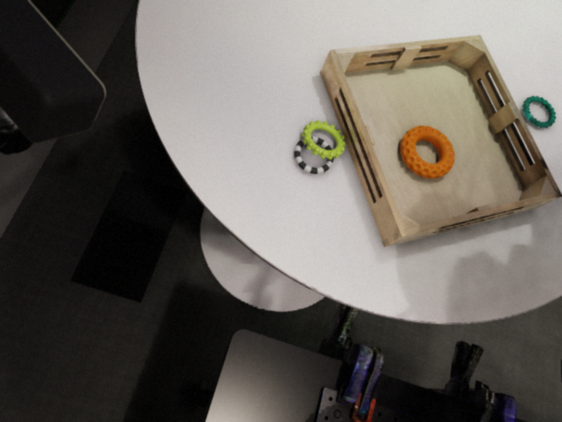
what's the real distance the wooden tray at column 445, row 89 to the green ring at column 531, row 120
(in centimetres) 16.1cm
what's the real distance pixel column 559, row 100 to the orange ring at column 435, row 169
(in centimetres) 34.5cm
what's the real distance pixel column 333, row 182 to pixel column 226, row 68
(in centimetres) 24.0cm
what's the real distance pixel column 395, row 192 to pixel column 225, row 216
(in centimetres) 25.7cm
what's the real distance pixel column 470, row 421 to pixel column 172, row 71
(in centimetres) 69.2cm
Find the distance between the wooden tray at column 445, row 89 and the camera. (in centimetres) 75.2cm
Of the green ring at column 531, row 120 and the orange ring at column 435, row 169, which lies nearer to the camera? The orange ring
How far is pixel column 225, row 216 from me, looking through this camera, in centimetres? 59.1cm
